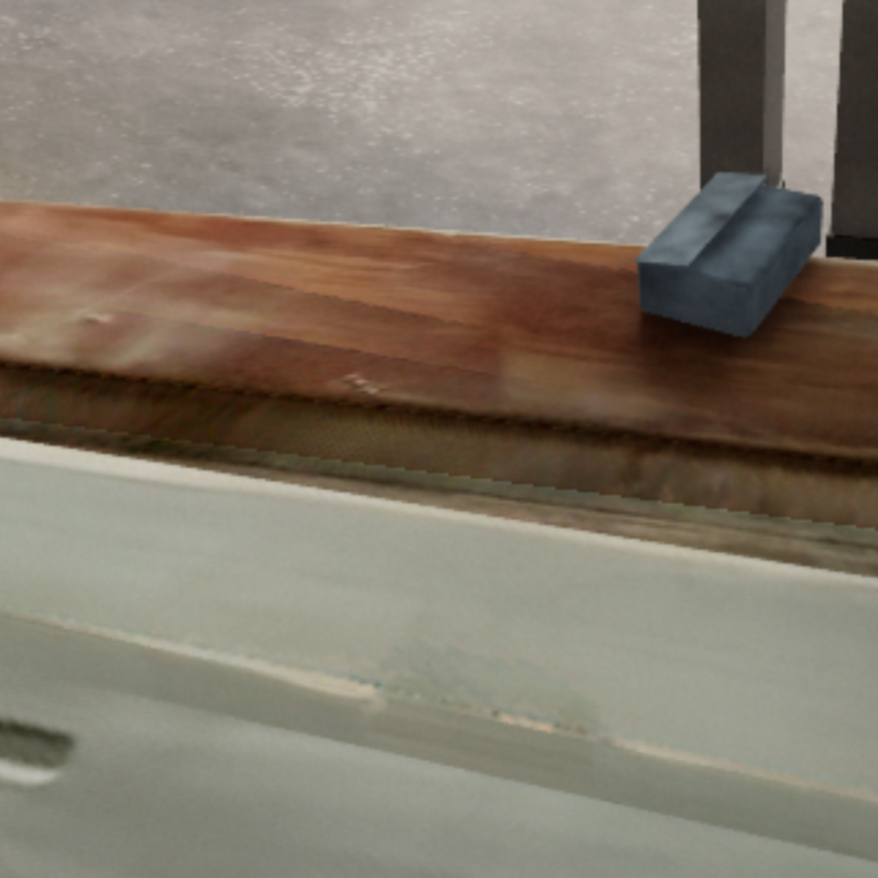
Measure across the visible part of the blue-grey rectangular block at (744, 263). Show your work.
Actual size ≈ 5.7 cm
Endpoints: (678, 213), (781, 292)
Apparent size = √((781 − 678)² + (292 − 213)²) = 130 px
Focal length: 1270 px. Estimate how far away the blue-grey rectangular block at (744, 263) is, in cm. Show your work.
Distance from the camera = focal length × actual size / apparent size = 1270 × 5.7 / 130 = 55.7 cm
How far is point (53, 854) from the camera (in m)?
0.284
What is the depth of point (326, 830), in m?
0.281
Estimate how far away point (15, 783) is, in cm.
30.0
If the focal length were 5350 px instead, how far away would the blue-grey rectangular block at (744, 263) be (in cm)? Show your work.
Distance from the camera = focal length × actual size / apparent size = 5350 × 5.7 / 130 = 234.6 cm
